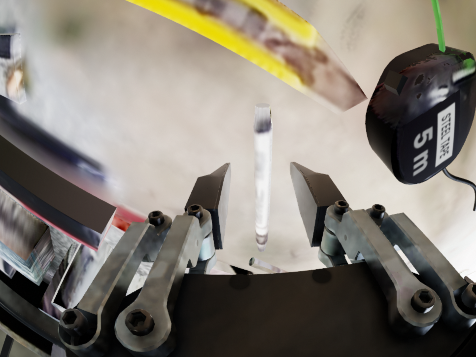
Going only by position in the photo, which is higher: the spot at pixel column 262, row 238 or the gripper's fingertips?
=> the gripper's fingertips
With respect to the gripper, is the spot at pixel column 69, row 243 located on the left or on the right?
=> left
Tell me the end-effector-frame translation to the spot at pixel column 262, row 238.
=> right: 4 mm, down: 65 mm and forward: 9 mm
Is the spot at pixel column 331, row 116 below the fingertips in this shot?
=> no
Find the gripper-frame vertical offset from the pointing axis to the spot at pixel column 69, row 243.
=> down: 106 mm
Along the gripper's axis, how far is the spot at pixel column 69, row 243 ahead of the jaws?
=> about 16 mm
